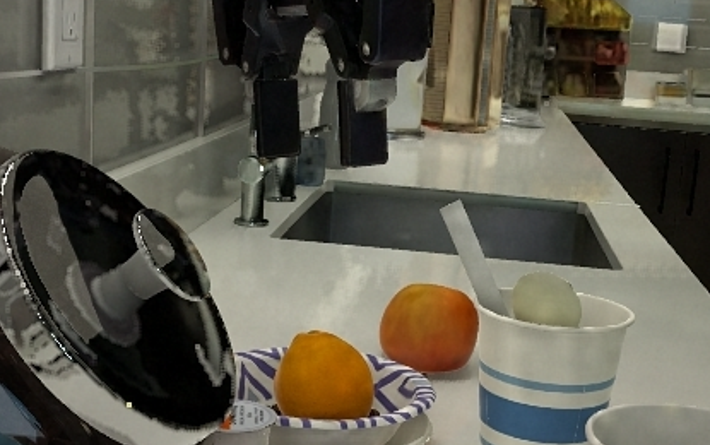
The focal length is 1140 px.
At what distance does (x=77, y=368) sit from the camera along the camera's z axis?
378mm

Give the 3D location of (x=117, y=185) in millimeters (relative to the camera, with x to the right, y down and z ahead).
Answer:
(-99, -15, 480)

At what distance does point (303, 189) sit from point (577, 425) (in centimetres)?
113.5

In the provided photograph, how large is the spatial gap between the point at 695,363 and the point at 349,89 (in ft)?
1.83

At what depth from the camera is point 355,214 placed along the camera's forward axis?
1.84m

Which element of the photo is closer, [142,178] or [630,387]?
[630,387]

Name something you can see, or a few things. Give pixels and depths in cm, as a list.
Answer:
- red orange fruit [445,341]: 84.2 cm

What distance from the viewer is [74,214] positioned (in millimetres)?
429

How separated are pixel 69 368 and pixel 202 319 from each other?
97mm

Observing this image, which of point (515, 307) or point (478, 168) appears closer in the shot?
point (515, 307)

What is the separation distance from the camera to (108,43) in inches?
41.50

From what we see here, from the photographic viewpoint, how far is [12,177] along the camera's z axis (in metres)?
0.41

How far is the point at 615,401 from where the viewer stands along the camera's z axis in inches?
32.54

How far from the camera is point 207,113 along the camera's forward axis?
4.686 ft

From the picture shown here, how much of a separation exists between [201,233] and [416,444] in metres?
0.70

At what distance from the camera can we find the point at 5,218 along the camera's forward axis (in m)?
0.39

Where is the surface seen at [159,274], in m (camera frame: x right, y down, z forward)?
(-0.070, 0.019, 0.412)

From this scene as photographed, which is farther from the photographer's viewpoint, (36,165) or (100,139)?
(100,139)
